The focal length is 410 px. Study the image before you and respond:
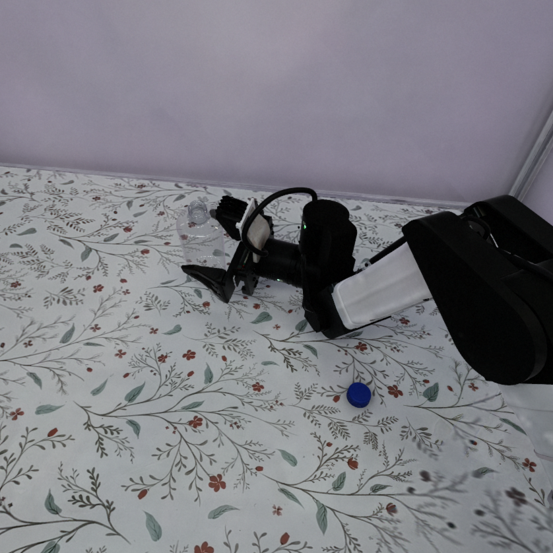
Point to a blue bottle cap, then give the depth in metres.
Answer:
(359, 396), 0.532 metres

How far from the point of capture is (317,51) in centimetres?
70.3

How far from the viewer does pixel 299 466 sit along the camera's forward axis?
47.9cm

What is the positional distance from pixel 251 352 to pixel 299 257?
15.2 centimetres

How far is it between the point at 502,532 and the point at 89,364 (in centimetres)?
51.5

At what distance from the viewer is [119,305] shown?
2.035 ft

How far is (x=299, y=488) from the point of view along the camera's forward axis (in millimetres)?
462

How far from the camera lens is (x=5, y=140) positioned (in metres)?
0.850

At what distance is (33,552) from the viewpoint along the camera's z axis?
40.2 cm

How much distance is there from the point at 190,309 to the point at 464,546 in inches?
17.10

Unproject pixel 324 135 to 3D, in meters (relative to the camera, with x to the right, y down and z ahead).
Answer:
(0.096, -0.285, 0.813)

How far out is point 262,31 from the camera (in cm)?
68.4

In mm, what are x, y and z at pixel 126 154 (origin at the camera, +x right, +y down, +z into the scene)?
(-324, -265, 861)

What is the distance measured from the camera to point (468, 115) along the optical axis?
77.2 cm

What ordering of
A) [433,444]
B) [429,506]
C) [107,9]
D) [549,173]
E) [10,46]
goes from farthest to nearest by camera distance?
[549,173] > [10,46] > [107,9] > [433,444] > [429,506]

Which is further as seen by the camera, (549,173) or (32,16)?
(549,173)

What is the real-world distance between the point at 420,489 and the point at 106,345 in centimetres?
42.9

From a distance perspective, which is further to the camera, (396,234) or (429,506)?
(396,234)
